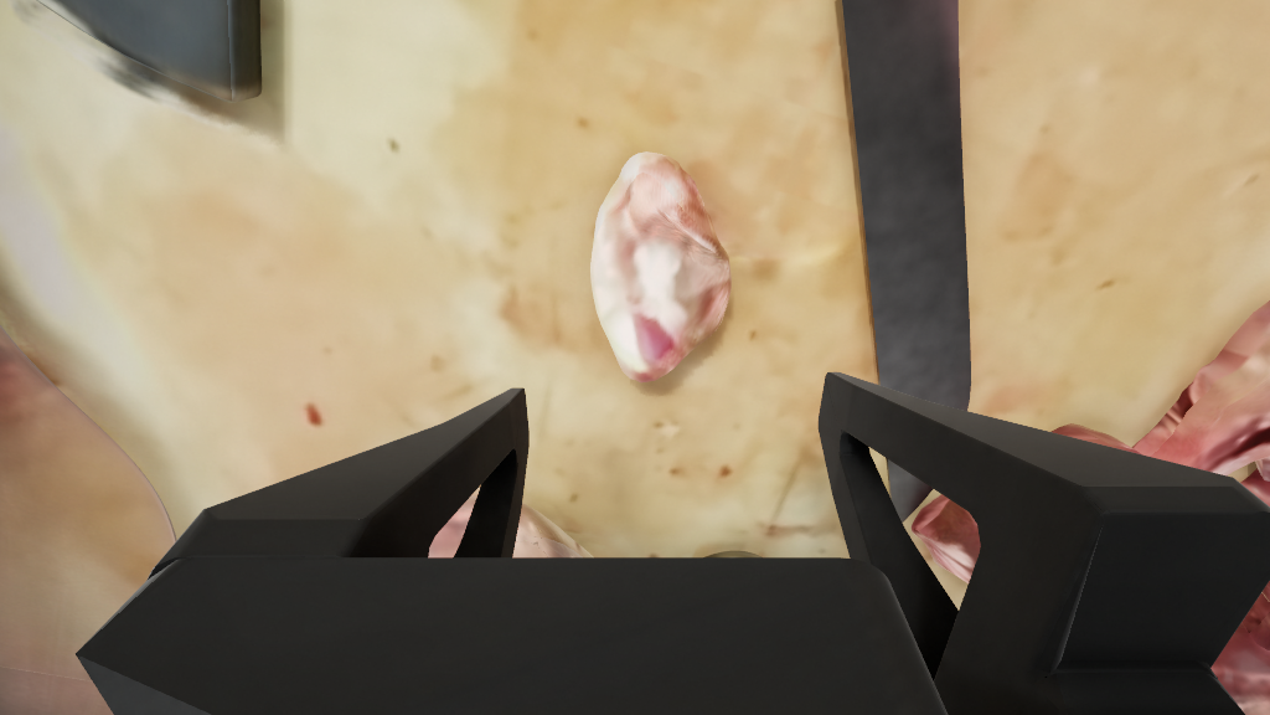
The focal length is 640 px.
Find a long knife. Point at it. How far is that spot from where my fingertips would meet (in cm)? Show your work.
Where the fingertips would meet: pixel (674, 406), depth ≈ 14.1 cm
Long knife: pixel (918, 248), depth ≈ 18.3 cm
Ahead = object depth - fingertip depth = 18.3 - 14.1 = 4.2 cm
Right of the fingertips ≈ 7.2 cm
Down from the fingertips ≈ -4.1 cm
Distance = √(ahead² + right² + down²) = √(4.2² + 7.2² + (-4.1)²) = 9.3 cm
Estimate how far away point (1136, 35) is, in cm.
15.9
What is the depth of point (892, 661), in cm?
5.0
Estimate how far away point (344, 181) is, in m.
0.18
